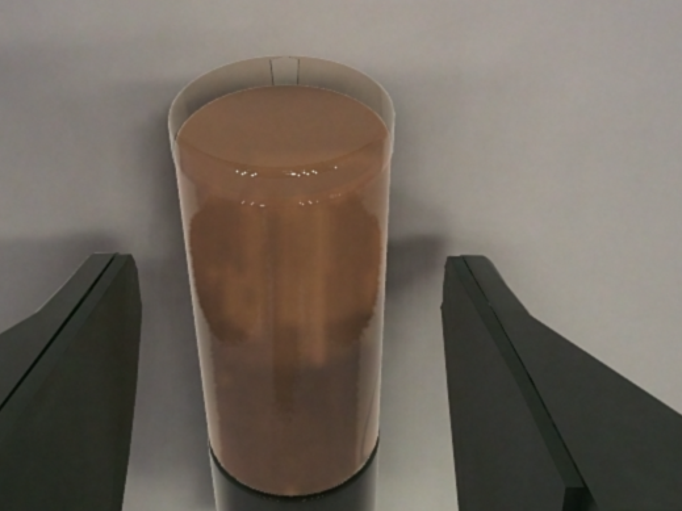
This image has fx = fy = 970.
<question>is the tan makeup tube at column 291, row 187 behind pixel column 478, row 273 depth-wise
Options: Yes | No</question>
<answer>No</answer>
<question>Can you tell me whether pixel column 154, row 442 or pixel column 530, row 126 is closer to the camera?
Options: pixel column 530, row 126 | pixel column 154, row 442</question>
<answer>pixel column 530, row 126</answer>
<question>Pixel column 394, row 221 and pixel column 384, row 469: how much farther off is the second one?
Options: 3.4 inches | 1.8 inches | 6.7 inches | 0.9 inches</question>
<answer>1.8 inches</answer>
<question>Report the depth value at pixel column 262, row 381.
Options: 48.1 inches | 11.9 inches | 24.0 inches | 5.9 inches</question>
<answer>5.9 inches</answer>
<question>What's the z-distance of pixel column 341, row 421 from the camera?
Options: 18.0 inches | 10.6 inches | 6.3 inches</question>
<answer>6.3 inches</answer>
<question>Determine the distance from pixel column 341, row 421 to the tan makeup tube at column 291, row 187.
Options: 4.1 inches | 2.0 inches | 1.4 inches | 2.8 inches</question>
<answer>2.0 inches</answer>
